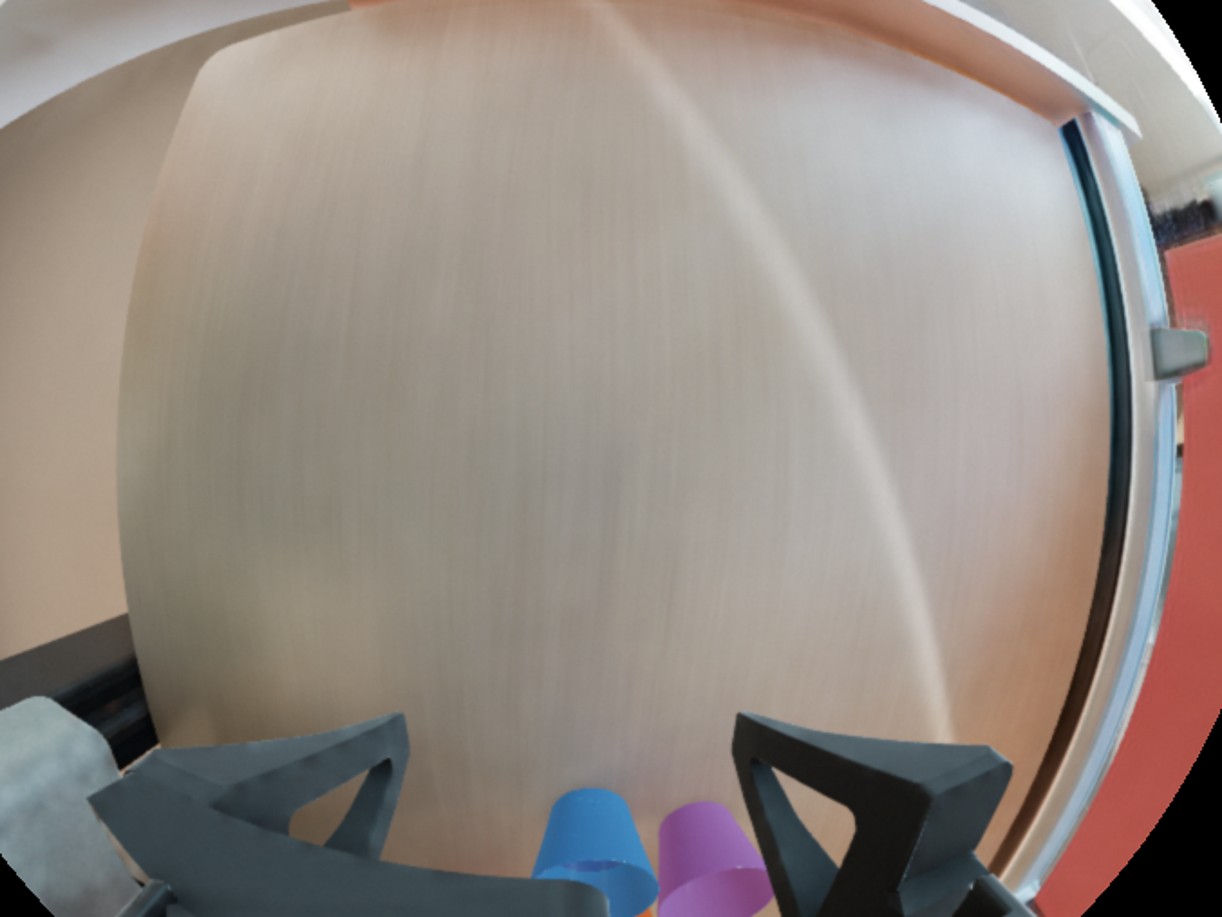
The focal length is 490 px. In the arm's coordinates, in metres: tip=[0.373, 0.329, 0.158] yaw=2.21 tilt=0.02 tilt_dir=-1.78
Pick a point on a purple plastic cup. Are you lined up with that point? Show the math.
Purple plastic cup: pixel (693, 861)
Spot straight below the gripper: (573, 571)
Offset right in the picture ≈ 0.075 m
Offset up in the picture ≈ -0.183 m
Picture right, in the arm's axes = (cos(yaw), sin(yaw)) = (cos(2.21), sin(2.21)) = (-0.597, 0.803)
Picture up, in the arm's axes = (-sin(yaw), cos(yaw)) = (-0.803, -0.597)
Move = offset right · picture right + offset up · picture up = 0.075 · (-0.597, 0.803) + (-0.183) · (-0.803, -0.597) = (0.102, 0.169) m
New position = tip + move = (0.373, 0.329) + (0.102, 0.169) = (0.475, 0.498) m
Distance to move = √(0.102² + 0.169²) = 0.197 m
Lined up (within 0.02 m)? 0.197 ≥ 0.02, so no
